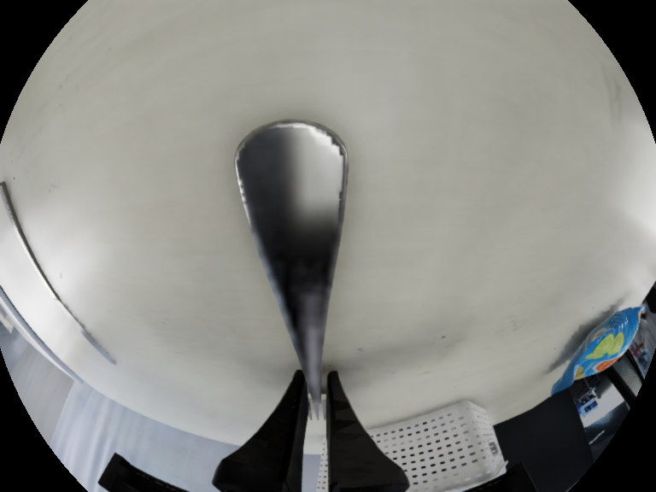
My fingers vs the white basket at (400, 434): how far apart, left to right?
right by 80 mm
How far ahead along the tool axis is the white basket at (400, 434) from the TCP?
33 mm
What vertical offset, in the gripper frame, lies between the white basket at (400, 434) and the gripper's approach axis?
down by 132 mm
